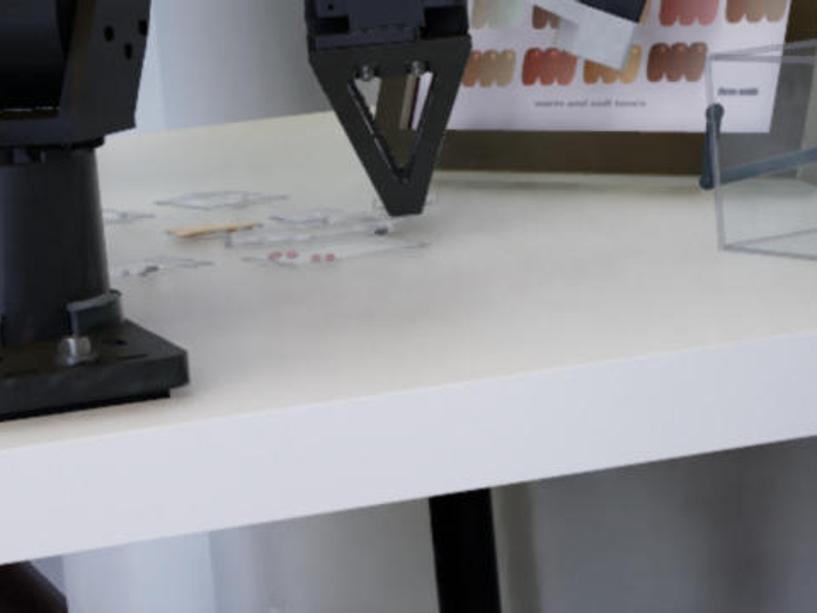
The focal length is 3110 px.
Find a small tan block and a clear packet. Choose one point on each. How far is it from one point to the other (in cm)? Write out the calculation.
Small tan block: pixel (215, 227), depth ~ 137.1 cm
Clear packet: pixel (206, 205), depth ~ 146.6 cm
Difference across the image ~ 1.7 cm
Depth difference = 146.6 - 137.1 = 9.5 cm
Total distance = sqrt(difference across the image**2 + depth difference**2) = sqrt(1.7**2 + 9.5**2) = 9.7 cm
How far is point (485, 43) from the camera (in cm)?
149.5
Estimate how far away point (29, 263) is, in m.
1.014
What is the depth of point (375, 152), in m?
1.299
